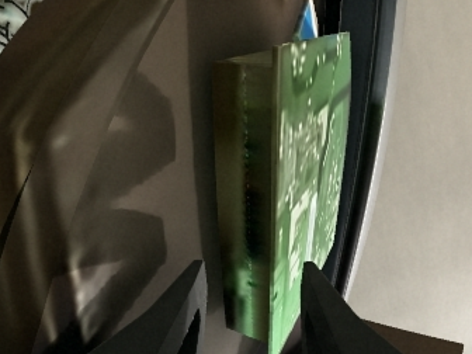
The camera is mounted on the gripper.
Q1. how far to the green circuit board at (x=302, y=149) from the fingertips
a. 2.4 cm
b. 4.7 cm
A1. b

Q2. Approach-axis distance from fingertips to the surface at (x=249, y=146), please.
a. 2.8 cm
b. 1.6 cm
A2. a

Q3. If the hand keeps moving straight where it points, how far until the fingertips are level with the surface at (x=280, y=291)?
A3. 1.8 cm

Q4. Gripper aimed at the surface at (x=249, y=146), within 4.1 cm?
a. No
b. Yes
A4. b

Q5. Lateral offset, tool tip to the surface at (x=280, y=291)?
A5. right by 1.0 cm

